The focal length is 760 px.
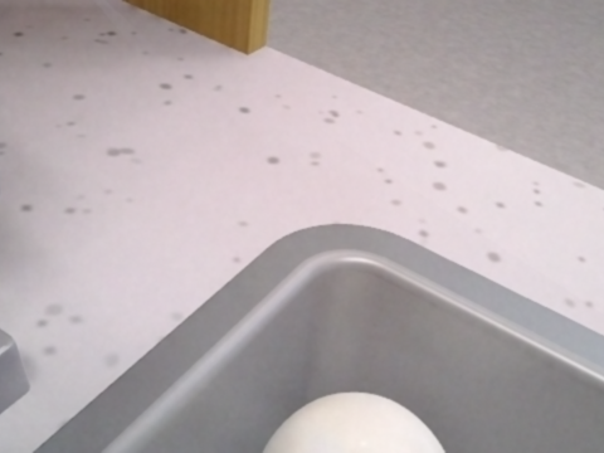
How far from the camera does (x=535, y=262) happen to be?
0.208 m

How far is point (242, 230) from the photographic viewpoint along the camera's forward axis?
0.204 metres

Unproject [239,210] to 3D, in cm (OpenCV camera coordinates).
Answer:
(-1.7, -0.4, 21.0)

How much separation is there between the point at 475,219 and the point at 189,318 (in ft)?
0.302

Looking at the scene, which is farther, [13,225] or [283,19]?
[283,19]

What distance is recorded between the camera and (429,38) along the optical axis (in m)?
1.751

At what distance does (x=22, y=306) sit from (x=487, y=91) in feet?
4.961

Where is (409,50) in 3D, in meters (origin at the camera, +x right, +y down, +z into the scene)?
(0.241, -0.394, 1.686)

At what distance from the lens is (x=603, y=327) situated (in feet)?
0.625

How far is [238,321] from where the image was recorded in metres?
0.175

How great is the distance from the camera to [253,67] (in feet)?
0.900

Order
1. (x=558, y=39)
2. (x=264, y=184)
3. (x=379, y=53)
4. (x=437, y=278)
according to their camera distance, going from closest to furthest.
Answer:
(x=437, y=278) < (x=264, y=184) < (x=379, y=53) < (x=558, y=39)

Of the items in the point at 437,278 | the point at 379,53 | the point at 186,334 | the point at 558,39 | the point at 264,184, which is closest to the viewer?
the point at 186,334

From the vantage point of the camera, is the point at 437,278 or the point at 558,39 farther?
the point at 558,39

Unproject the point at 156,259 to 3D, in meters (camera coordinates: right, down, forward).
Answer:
(-0.036, 0.008, 0.191)

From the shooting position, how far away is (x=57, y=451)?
0.144 metres

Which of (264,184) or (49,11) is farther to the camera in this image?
(49,11)

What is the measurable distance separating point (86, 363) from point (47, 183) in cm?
6.6

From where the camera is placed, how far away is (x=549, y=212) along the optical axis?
227 mm

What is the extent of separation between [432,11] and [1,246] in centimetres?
181.3

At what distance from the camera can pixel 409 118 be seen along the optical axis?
0.852 ft

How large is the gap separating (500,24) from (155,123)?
70.05 inches

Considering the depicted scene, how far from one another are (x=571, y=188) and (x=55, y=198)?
6.13 inches
